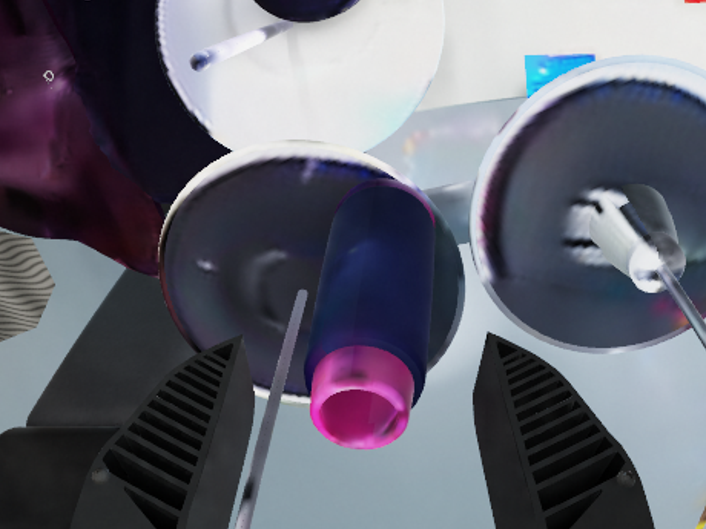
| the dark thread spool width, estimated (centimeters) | 3.1 |
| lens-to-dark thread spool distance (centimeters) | 12.5 |
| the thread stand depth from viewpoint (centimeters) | 21.1 |
